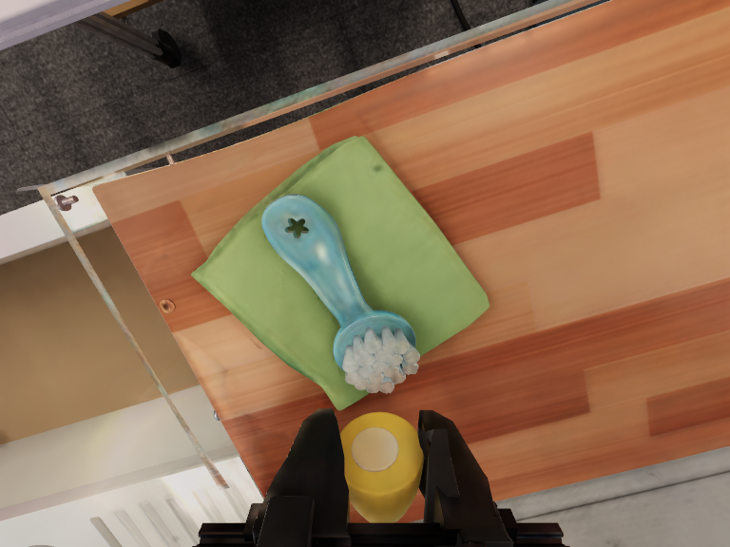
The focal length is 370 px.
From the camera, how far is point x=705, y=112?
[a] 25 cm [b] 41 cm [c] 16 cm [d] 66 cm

c

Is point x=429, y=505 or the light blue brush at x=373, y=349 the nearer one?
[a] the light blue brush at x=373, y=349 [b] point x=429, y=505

b

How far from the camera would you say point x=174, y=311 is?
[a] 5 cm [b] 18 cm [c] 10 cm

b

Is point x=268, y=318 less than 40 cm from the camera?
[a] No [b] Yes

b

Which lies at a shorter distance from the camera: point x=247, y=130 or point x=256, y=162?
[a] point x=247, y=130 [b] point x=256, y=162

b

